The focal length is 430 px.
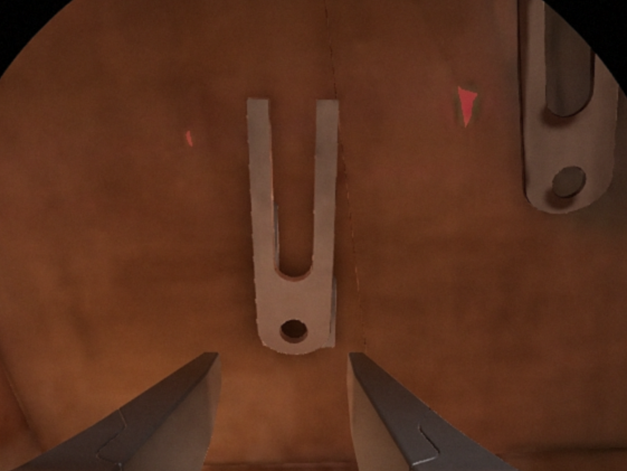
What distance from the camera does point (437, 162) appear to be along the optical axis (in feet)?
0.43

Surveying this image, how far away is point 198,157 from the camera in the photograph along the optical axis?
0.13 meters

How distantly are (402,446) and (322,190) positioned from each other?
0.260 ft

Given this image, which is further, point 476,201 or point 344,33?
point 476,201

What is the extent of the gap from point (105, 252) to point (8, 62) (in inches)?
5.70

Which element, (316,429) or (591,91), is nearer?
(591,91)

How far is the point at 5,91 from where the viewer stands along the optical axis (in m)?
0.12

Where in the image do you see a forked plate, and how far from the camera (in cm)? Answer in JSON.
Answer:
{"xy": [286, 293], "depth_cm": 14.5}

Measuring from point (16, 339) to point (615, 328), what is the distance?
0.718 ft

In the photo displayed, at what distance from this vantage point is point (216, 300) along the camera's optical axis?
15.3 centimetres

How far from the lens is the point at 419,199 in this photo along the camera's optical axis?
136mm

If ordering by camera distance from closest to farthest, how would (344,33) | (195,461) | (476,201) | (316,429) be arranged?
1. (195,461)
2. (344,33)
3. (476,201)
4. (316,429)

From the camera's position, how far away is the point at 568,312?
15.1 centimetres

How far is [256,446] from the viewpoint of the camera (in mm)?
179

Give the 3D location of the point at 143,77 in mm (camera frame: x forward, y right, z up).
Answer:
(123, -48, 44)

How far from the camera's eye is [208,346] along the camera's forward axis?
160mm

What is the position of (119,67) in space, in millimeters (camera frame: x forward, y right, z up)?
(122, -54, 47)

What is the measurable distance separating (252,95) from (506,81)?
0.07 metres
